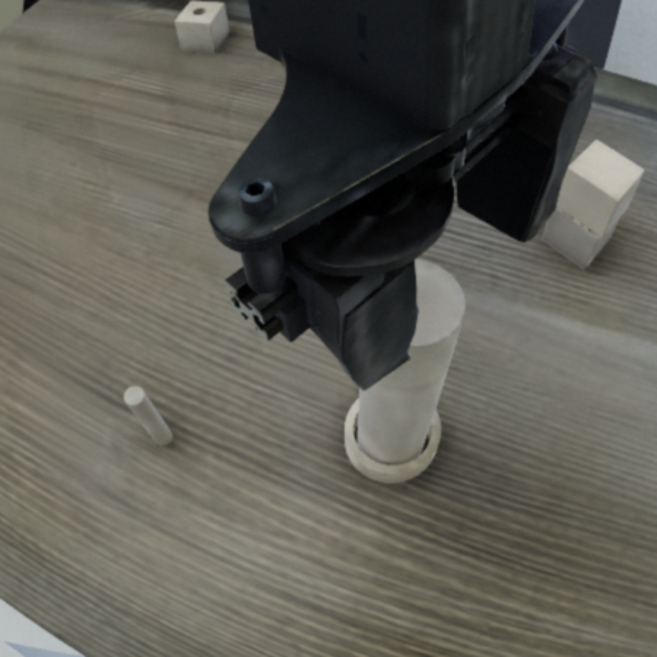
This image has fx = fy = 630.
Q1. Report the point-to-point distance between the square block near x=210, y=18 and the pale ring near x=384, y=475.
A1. Approximately 334mm.

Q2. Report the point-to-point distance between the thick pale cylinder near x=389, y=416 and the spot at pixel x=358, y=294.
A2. Approximately 120mm.

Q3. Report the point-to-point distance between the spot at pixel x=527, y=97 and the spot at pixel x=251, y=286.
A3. Approximately 75mm.

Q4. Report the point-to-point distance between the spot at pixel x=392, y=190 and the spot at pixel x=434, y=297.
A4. Approximately 66mm.

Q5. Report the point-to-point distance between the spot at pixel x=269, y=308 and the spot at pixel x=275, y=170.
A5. Approximately 23mm.

